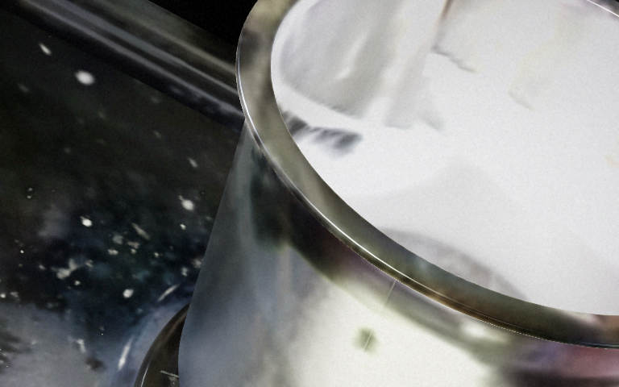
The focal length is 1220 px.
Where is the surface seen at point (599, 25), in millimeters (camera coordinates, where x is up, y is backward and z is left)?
(68, -497, -118)

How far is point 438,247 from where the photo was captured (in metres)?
0.592

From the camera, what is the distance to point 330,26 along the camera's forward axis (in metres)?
0.473

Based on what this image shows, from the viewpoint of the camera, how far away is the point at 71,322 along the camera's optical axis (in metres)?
0.535

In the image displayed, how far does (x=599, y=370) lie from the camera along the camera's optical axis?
36.9cm

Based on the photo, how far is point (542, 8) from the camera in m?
0.501

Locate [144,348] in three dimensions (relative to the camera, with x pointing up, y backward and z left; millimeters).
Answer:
(-68, -536, 72)

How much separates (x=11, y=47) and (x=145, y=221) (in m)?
0.139

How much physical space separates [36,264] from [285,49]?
0.177 meters

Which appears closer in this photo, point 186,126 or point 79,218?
point 79,218

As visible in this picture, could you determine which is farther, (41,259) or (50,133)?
(50,133)

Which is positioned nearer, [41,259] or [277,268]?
[277,268]

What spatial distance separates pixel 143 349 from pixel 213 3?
0.737 feet

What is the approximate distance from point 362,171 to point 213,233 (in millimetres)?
124

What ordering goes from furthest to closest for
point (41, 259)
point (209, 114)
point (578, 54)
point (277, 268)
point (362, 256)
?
point (209, 114) → point (41, 259) → point (578, 54) → point (277, 268) → point (362, 256)

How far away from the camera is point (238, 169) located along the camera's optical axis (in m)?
0.415

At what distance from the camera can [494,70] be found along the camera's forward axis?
1.721 ft

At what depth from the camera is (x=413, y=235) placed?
0.591 meters

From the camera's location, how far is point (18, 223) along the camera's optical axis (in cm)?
56.8

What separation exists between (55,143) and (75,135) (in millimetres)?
13

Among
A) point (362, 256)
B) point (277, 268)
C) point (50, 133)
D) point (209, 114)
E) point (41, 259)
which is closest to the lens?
point (362, 256)

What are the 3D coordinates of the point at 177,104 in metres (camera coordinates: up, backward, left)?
(0.048, -0.664, 0.071)

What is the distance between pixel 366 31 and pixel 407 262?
17.2 cm
